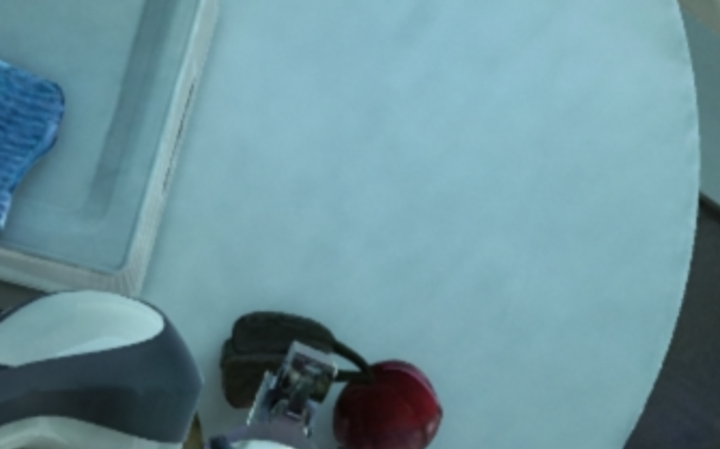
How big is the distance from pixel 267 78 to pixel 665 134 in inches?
14.11

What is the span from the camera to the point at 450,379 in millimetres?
1137

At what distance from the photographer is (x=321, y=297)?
44.36 inches

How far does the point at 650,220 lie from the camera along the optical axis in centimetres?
119.3

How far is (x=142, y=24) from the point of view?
97.3 cm

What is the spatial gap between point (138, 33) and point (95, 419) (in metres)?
0.448

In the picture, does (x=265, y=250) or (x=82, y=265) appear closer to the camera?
(x=82, y=265)

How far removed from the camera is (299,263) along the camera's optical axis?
44.40 inches

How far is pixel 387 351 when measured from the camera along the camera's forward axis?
1.131 meters

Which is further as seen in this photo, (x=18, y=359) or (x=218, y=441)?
(x=218, y=441)

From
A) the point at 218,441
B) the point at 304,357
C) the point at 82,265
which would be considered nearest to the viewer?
the point at 218,441

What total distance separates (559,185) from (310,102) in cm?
22.9

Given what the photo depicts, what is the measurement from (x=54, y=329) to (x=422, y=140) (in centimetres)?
60.9

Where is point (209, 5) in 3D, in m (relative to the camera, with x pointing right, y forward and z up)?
(-0.115, 1.048, 0.168)

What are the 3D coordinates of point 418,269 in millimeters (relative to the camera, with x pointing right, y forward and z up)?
(49, 1146, -38)

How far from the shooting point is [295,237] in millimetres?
1130

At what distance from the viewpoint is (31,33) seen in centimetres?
95.8
